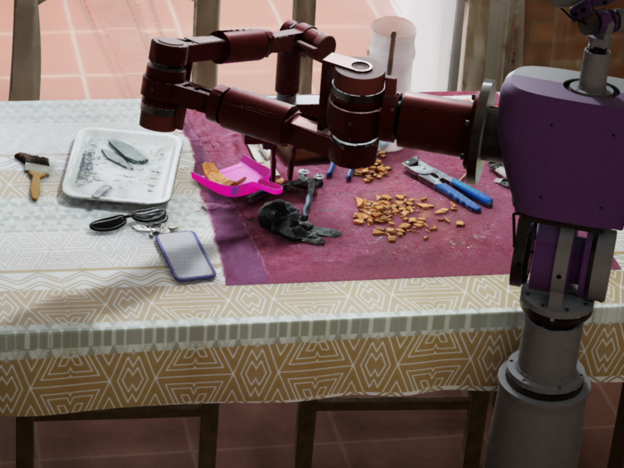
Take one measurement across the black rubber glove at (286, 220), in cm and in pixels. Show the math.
Physical size: about 14.0 cm
Edge pixels: (261, 207), (325, 241)
Size in pixels = sqrt((325 - 261)^2 + (241 - 207)^2) = 72 px
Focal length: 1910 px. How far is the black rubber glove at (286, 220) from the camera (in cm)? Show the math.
Depth = focal length * physical size / size in pixels = 1910 * 14.0 / 72 = 371.4 cm
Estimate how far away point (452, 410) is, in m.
4.486
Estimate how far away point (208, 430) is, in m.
4.118
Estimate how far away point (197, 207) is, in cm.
365.1
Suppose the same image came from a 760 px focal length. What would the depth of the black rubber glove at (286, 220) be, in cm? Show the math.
Depth = focal length * physical size / size in pixels = 760 * 14.0 / 72 = 147.8 cm
